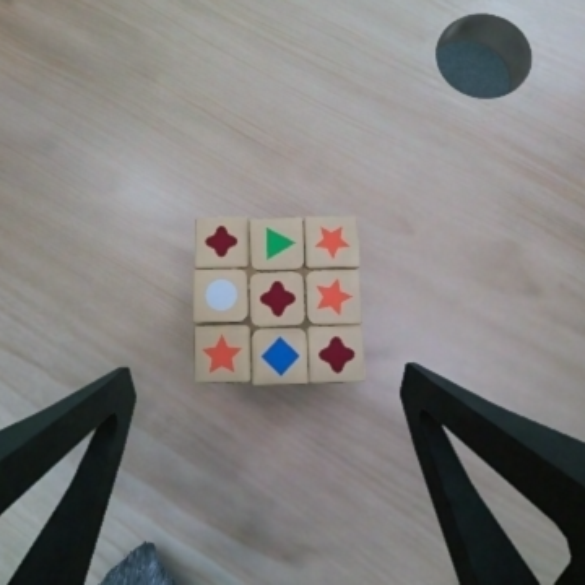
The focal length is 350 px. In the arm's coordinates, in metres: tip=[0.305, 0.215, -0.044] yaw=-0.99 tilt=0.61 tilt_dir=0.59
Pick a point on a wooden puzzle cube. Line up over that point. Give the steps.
Wooden puzzle cube: at (268, 291)
Going straight down, the gripper lands at: (267, 374)
Gap right in the image ≈ 0.001 m
Gap up in the image ≈ 0.029 m
Image right, in the arm's axes = (cos(yaw), sin(yaw)) = (cos(-0.99), sin(-0.99)) = (0.549, -0.836)
Image up, in the arm's axes = (-sin(yaw), cos(yaw)) = (0.836, 0.549)
Move = gap right × image right + gap up × image up = 0.001 × (0.549, -0.836) + 0.029 × (0.836, 0.549) = (0.025, 0.015) m
New position = tip + move = (0.305, 0.215) + (0.025, 0.015) = (0.330, 0.230) m
Length of the move = √(0.025² + 0.015²) = 0.029 m
Lined up before the move (within 0.02 m)? 0.029 ≥ 0.02, so no
